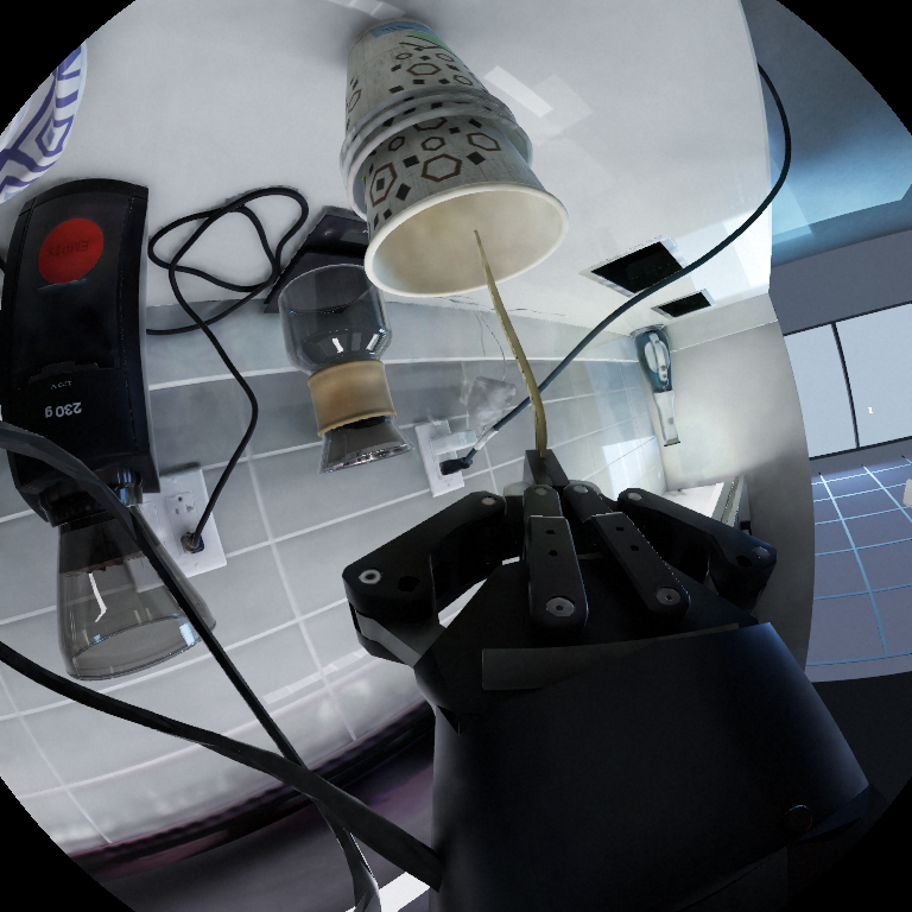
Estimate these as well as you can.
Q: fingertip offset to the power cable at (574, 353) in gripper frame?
Right: 4.0 in / up: 0.5 in / forward: 12.0 in

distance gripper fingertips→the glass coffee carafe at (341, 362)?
About 10.9 in

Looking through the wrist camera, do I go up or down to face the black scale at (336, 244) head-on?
Up

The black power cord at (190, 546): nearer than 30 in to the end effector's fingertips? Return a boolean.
True

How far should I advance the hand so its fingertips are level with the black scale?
About 9.7 in

